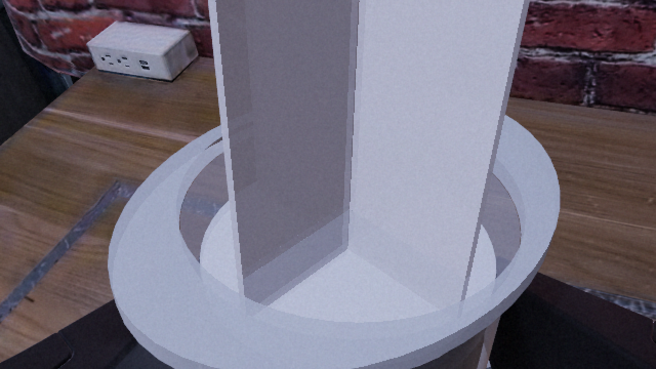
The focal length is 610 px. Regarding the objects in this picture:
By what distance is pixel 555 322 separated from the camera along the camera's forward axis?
8.2 centimetres

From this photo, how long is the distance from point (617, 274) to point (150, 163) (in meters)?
0.519

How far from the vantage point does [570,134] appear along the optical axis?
0.670m

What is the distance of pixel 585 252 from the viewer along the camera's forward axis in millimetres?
555

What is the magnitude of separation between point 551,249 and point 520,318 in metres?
0.504

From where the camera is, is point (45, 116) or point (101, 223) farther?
point (45, 116)

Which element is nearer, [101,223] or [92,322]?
[92,322]

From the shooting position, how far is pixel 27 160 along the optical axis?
0.776 meters

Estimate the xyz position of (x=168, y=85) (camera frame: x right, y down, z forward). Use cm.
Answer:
(-22.3, -13.9, 85.8)

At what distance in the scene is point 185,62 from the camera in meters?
0.874

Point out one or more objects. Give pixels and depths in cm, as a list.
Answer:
- white power outlet box [168, 60]: 84.2 cm

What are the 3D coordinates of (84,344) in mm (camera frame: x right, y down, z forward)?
(-28, 18, 70)

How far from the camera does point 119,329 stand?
0.074 m

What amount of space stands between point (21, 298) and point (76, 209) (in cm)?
12.2

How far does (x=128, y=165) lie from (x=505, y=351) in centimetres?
69.9

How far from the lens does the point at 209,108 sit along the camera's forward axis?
2.637 ft

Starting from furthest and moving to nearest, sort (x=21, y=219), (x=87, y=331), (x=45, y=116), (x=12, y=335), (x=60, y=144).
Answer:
(x=45, y=116), (x=60, y=144), (x=21, y=219), (x=12, y=335), (x=87, y=331)

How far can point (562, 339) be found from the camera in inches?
3.18
